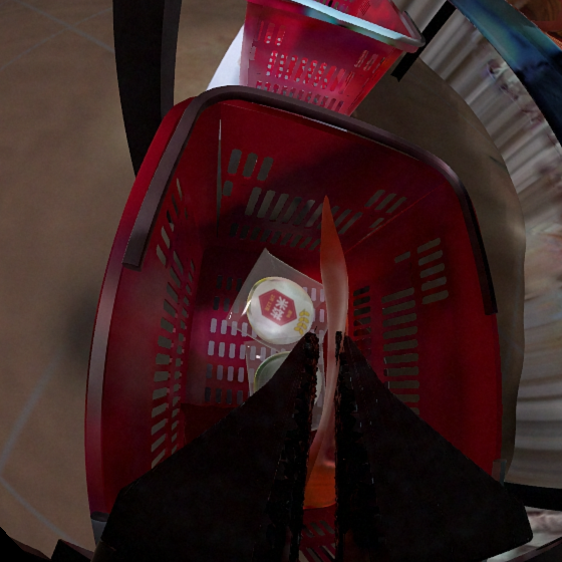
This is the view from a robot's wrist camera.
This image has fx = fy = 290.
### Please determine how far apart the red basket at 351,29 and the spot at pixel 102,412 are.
Around 14.8 inches

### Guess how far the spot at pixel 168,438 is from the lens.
Around 7.9 inches

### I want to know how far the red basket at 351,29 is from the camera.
Around 8.7 inches

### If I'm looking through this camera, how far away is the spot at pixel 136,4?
Around 4.5 inches

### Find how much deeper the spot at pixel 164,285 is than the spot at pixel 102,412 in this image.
Around 3.4 inches

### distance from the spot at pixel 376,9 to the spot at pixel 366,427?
Around 22.7 inches

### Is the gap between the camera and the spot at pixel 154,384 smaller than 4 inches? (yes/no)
No

